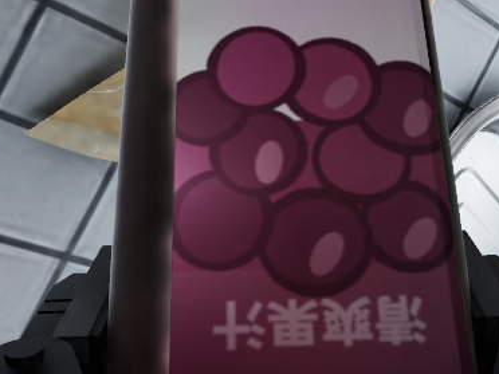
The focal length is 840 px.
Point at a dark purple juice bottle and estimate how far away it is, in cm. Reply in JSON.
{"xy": [235, 69], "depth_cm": 13.3}
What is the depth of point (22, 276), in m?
0.284
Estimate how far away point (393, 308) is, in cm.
11.5
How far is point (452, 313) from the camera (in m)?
0.116
